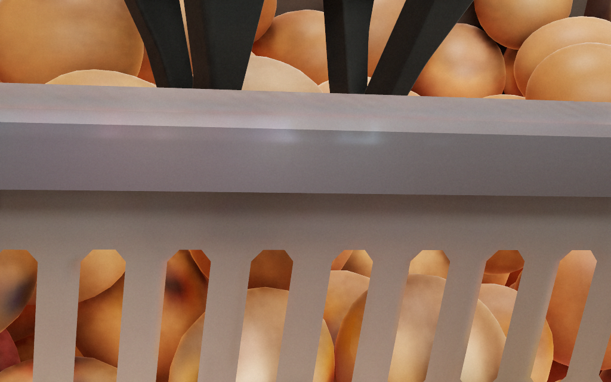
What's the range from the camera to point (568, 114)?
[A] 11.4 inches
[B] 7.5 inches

A

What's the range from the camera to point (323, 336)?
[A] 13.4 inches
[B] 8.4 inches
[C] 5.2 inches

A

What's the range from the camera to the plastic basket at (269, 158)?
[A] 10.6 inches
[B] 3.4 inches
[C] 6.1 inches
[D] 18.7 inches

A

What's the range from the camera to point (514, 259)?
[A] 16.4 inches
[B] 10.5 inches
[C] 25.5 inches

A

